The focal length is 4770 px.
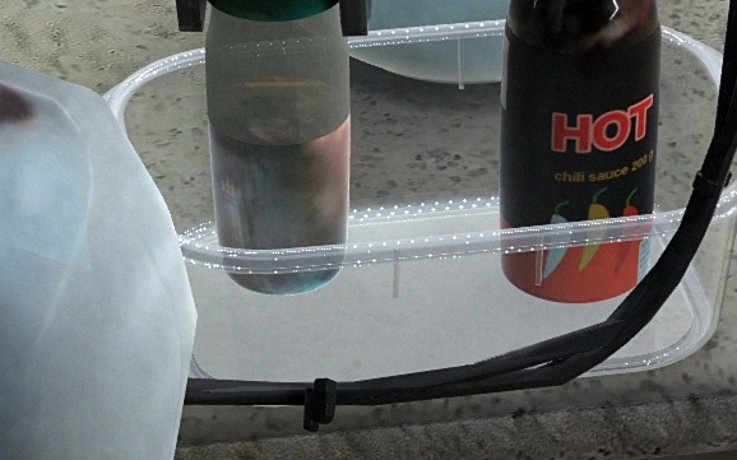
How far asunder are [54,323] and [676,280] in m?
0.507

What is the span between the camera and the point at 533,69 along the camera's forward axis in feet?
4.571

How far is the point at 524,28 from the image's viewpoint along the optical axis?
1392 millimetres

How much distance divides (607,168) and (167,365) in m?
0.614

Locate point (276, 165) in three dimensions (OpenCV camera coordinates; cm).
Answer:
(-2.7, -1.9, 137.9)

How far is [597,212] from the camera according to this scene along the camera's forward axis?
1411 mm

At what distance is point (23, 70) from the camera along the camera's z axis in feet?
2.650

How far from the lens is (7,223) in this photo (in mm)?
773

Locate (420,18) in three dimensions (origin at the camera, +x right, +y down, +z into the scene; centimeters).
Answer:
(1.6, -6.7, 150.4)

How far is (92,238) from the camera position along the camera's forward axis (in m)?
0.784

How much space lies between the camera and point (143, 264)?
0.798 m

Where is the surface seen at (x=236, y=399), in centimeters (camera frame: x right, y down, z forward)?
(-3.4, 4.3, 121.4)

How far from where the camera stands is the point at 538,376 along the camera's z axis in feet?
4.132

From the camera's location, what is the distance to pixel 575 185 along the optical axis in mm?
1406
